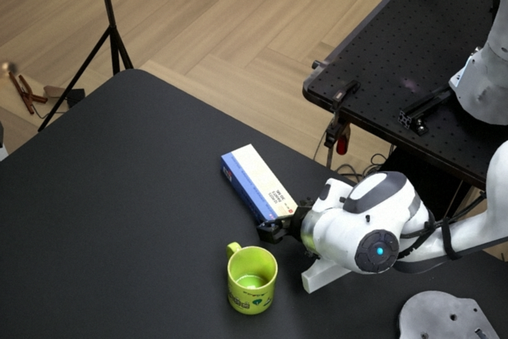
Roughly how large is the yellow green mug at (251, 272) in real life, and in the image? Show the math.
Physical size ≈ 12.4 cm
Opposite edges: (251, 246), (253, 314)
Size in pixels = √((253 − 251)² + (314 − 246)²) = 68 px
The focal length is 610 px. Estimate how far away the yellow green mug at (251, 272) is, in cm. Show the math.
Distance = focal length × physical size ÷ size in pixels = 610 × 12.4 ÷ 68 = 111.2 cm
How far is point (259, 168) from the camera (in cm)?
125.2
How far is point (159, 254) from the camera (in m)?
1.149
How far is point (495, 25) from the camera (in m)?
1.107
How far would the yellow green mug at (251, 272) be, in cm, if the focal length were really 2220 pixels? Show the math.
Distance = focal length × physical size ÷ size in pixels = 2220 × 12.4 ÷ 68 = 404.8 cm
